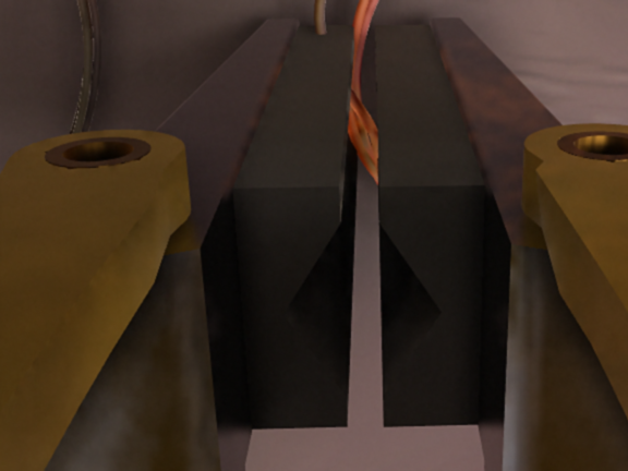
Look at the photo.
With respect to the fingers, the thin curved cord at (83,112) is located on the left.
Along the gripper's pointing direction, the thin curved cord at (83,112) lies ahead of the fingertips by 0.011m.
